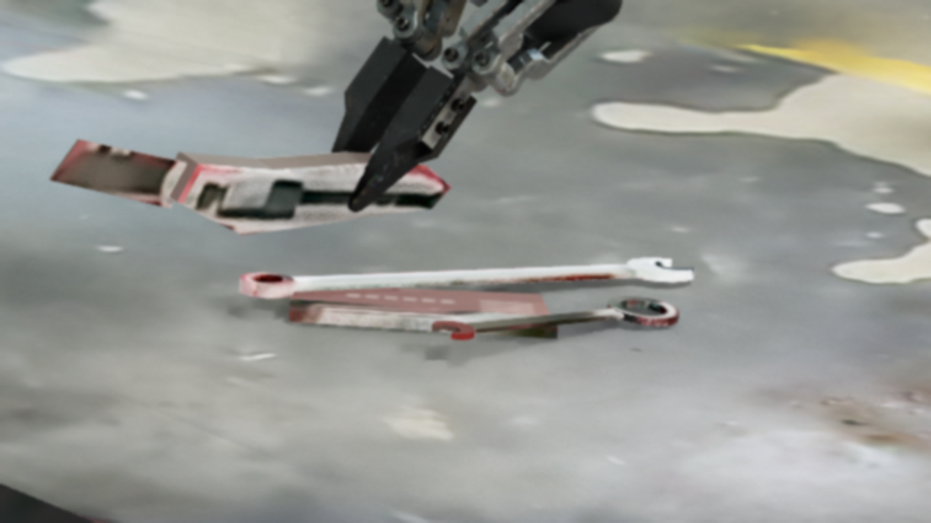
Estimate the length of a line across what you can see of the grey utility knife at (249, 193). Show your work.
Actual span ≈ 2.7 cm
Opposite edges: (247, 233), (251, 158)
Span in the image = √((251 - 247)² + (233 - 158)²) = 75 px
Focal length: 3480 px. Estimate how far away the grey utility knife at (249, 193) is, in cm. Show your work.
Distance = focal length · actual span / span in the image = 3480 · 2.7 / 75 = 125.3 cm
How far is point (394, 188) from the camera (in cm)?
128.9
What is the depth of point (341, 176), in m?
1.262
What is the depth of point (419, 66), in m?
1.287
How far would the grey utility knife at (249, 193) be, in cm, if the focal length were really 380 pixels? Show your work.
Distance = focal length · actual span / span in the image = 380 · 2.7 / 75 = 13.7 cm
